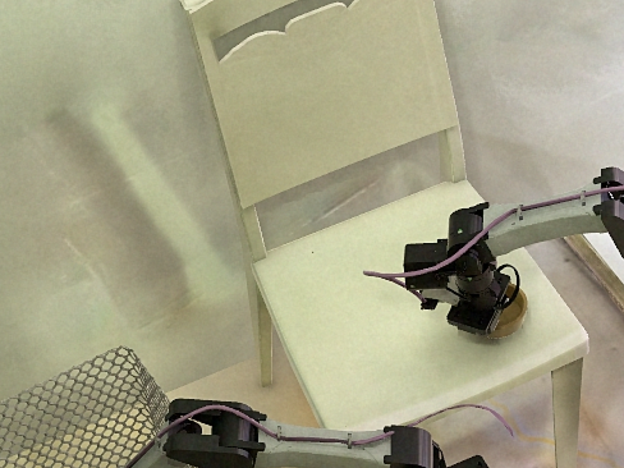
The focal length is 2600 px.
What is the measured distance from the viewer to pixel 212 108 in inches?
156.05

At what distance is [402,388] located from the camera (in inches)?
156.64

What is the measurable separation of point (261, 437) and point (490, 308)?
404 mm

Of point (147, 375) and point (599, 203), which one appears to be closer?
point (599, 203)

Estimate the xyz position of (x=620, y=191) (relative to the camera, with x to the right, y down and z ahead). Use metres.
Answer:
(0.442, -0.061, 3.726)

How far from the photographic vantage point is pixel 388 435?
12.434ft

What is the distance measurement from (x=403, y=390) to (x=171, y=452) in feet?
1.387

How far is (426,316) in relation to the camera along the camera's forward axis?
4.060 meters

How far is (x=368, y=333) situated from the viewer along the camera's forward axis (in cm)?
405.1

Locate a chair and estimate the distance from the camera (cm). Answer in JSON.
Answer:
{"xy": [317, 311], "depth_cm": 408.8}

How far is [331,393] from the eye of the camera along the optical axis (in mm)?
3986

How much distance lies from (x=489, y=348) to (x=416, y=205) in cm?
31.4

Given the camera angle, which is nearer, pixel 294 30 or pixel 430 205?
pixel 294 30

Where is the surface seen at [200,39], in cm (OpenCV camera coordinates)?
(-16.7, -29.1, 388.0)

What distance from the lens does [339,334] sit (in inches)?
159.67

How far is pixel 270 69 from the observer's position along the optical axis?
3.954m
